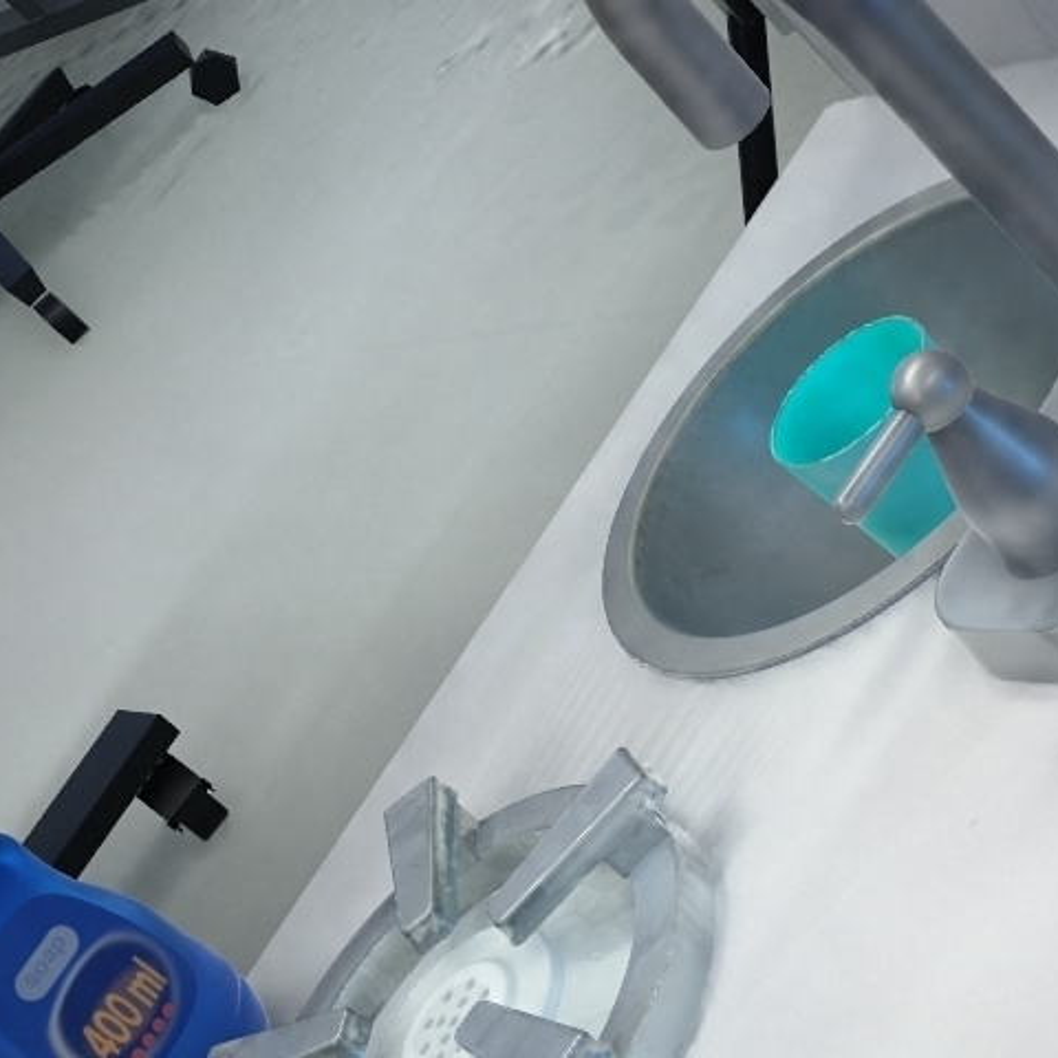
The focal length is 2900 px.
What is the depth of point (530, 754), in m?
0.726
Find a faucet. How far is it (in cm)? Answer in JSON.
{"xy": [902, 36], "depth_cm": 56.5}
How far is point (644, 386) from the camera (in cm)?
81.8
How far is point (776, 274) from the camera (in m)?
0.805
